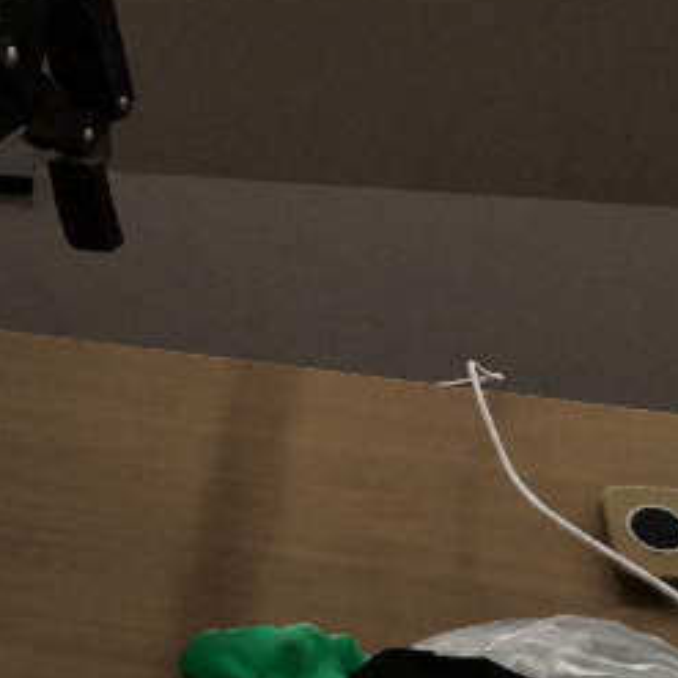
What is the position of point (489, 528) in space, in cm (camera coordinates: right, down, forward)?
(7.0, 8.8, 76.0)

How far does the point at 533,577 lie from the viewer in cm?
74.0

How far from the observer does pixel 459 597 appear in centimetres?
72.7

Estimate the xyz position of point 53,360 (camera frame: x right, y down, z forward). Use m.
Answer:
(-0.148, 0.012, 0.813)

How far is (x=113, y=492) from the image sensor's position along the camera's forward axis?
0.75 meters

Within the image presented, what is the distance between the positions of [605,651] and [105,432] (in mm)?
278

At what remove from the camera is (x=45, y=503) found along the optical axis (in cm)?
74.0

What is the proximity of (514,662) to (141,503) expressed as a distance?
0.728 ft

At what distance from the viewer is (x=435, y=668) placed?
52.2 cm

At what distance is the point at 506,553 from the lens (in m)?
0.75

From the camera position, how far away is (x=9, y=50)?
0.50 m

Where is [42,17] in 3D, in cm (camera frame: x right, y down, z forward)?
(-9.9, -10.8, 51.9)

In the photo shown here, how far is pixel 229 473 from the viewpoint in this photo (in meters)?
0.77

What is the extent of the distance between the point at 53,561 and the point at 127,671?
68 mm

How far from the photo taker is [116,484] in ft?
2.48
